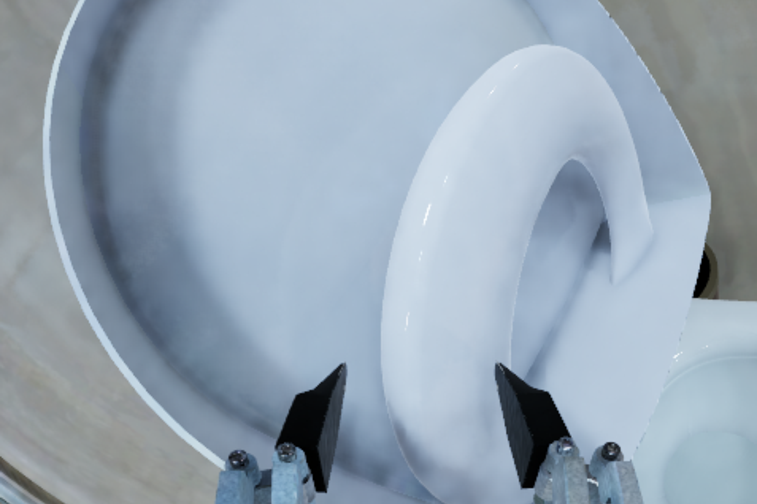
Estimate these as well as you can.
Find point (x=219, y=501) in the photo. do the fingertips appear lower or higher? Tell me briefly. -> In the photo, the fingertips appear higher than point (x=219, y=501).
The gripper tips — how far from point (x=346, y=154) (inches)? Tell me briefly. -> Measured from the fingertips, point (x=346, y=154) is 4.8 in away.
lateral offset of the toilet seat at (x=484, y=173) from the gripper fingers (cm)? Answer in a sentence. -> The lateral move that lines the hand up with the toilet seat at (x=484, y=173) is 2.6 cm to the right.
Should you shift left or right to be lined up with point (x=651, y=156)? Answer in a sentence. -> With respect to the fingers, point (x=651, y=156) is located on the right.
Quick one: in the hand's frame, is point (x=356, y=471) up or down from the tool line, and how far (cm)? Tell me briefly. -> It's 11.1 cm down in the gripper's frame.
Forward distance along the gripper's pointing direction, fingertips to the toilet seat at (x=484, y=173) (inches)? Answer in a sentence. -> The toilet seat at (x=484, y=173) lies ahead of the gripper tips, along the gripper axis, by 0.7 in.
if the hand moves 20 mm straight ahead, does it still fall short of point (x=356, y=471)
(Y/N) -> Y
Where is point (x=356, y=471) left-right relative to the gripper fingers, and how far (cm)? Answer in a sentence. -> The TCP must translate sideways to align with point (x=356, y=471), by 3.9 cm to the left.
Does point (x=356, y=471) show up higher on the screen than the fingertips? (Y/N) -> N.
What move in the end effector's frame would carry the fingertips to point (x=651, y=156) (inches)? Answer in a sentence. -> It's 9.8 in to the right, 4.0 in up and 8.2 in forward in the gripper's frame.
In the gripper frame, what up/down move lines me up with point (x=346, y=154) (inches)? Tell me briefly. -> Move 3.4 in up.
